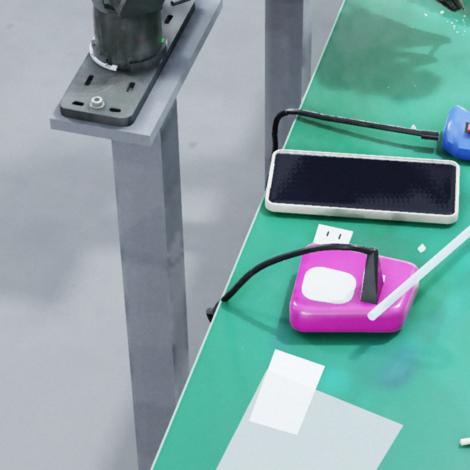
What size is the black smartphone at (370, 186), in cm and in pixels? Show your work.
True size ≈ 16.3 cm
Opposite edges: (268, 179), (458, 192)
Apparent size = sqrt((458 - 268)^2 + (192 - 179)^2) = 190 px
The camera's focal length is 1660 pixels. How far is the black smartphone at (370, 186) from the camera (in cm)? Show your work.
Depth = focal length * true size / apparent size = 1660 * 16.3 / 190 = 142.4 cm
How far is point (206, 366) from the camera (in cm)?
127.1
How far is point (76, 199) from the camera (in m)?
2.513
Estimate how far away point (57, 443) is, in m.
2.156
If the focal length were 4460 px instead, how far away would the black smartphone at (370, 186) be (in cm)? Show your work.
Depth = focal length * true size / apparent size = 4460 * 16.3 / 190 = 382.6 cm
